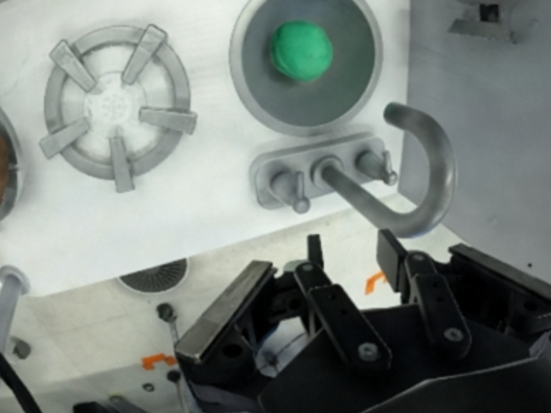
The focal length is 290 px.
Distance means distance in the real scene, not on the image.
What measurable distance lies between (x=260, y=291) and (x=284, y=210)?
224mm

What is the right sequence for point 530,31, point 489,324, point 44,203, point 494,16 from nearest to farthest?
point 489,324
point 530,31
point 494,16
point 44,203

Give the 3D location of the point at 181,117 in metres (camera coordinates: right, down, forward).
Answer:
(-0.076, -0.070, 0.217)

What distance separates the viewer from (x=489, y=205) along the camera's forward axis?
0.781ft

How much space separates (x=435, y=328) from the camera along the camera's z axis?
0.071 meters

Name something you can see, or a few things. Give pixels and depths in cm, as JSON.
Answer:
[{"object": "green ball", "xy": [297, 51], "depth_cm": 24.6}, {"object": "tap knob", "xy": [288, 186], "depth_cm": 26.5}, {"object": "tap spout", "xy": [351, 193], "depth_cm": 25.1}]

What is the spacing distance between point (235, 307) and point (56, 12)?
259 mm

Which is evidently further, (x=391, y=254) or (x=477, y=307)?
(x=391, y=254)

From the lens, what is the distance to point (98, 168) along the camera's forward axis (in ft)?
0.735

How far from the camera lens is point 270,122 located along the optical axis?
270mm

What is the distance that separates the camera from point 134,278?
82.6 centimetres

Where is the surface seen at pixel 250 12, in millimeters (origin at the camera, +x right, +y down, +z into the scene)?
(-25, -164, 210)

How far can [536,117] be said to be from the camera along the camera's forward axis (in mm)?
163

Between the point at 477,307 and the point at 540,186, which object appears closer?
the point at 477,307

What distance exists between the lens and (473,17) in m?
0.184

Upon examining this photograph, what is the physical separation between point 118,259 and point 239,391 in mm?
266

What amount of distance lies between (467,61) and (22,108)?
1.345ft

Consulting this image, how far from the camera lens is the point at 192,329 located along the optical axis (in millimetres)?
83
